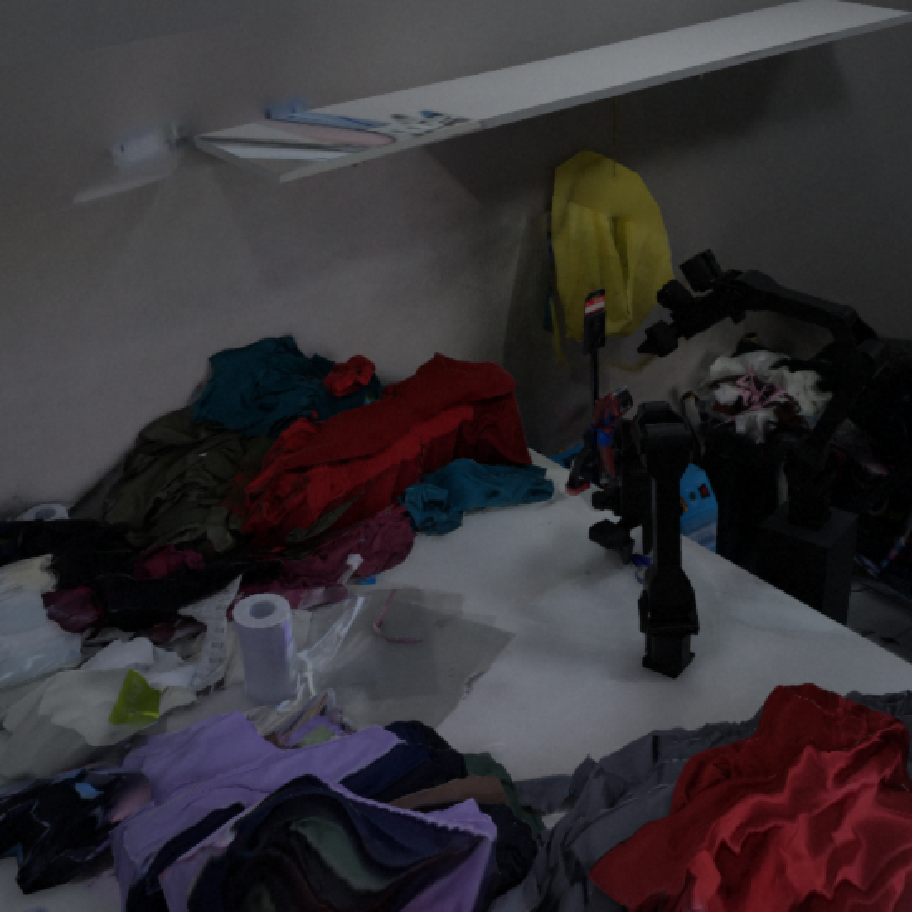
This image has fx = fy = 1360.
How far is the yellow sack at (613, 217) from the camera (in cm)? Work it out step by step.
Physical span ≈ 25.2 cm
Edges: (550, 228), (659, 210)
Span in the image = √((659 - 550)² + (228 - 210)²) = 110 px
Distance = focal length · physical span / span in the image = 1360 · 25.2 / 110 = 311.6 cm
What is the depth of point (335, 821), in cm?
168.0
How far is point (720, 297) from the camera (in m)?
2.512
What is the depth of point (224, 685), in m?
2.238
